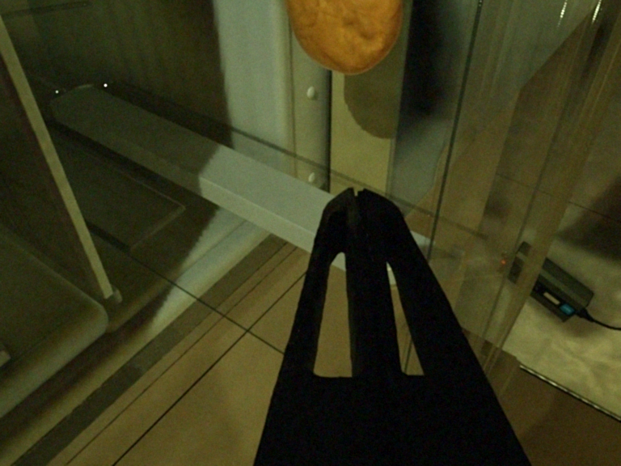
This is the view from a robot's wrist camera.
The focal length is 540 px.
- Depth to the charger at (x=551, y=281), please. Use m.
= 1.32
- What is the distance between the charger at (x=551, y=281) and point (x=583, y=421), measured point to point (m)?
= 0.46
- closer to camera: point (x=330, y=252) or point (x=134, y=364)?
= point (x=330, y=252)
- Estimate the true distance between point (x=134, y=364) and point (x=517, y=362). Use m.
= 1.48
